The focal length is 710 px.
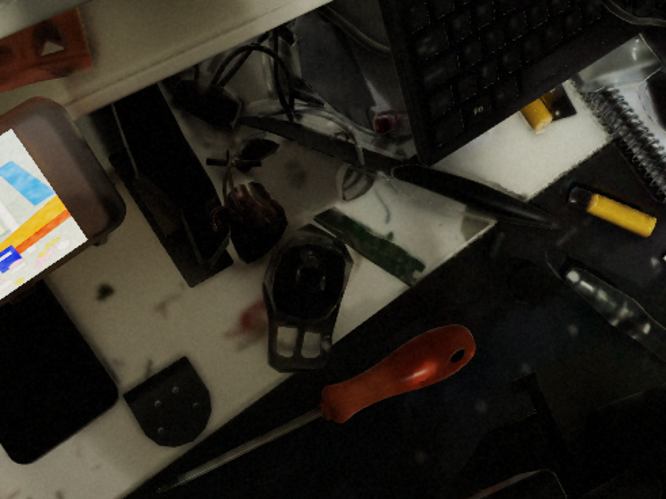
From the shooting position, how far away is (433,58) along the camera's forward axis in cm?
43.0

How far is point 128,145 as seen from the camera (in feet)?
1.444

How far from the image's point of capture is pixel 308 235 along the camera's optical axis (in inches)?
17.86

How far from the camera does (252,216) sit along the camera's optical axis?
0.427 meters

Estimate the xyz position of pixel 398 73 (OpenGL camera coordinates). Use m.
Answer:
(0.039, 0.105, -0.429)

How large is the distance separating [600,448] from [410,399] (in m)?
0.179

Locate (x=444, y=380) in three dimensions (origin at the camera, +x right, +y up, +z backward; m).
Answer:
(0.069, -0.082, -0.442)

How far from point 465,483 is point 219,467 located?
155mm

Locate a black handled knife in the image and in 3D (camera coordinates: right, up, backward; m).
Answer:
[512,210], at (0.121, 0.026, -0.482)

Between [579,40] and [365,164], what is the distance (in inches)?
6.63

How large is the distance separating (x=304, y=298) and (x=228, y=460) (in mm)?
102

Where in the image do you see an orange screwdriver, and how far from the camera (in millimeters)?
(430, 365), 414 millimeters

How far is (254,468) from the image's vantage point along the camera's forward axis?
405mm

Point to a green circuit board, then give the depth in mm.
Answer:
[388, 259], 463 mm

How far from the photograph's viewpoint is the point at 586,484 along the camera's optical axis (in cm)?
26.1

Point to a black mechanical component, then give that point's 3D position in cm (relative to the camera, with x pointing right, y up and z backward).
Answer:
(319, 270), at (-0.8, -1.3, -43.1)

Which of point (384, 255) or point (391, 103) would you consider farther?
point (391, 103)

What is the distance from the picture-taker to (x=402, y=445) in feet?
1.390

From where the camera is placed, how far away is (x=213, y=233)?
42.7cm

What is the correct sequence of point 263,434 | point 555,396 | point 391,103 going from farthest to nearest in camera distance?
point 391,103 > point 263,434 > point 555,396

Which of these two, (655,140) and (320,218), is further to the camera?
(655,140)
